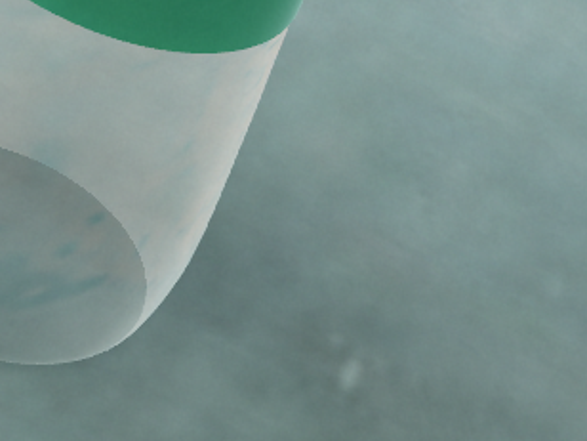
Question: how far away is the spot at pixel column 119, row 12 from the camera in this shot
I need it in mm.
Answer: 364 mm

Question: Calculate the distance from the spot at pixel column 521, row 392 to the spot at pixel column 572, row 193. I need it in mm.
Answer: 69 mm

Question: Say the depth of the spot at pixel column 540, row 147. I need it in mm.
Answer: 520 mm

Question: What's the distance between the spot at pixel column 547, row 377 and the spot at pixel column 119, row 12? I need it in mm.
Answer: 134 mm

Question: Give me the range from the camera to the spot at pixel column 547, row 377. I need it in mm.
Answer: 461 mm

Question: Is the spot at pixel column 389, row 279 out past 950 mm from the camera? Yes or no?
Answer: No

Question: Say the depth of the spot at pixel column 521, row 392. I need it in mm.
Answer: 454 mm

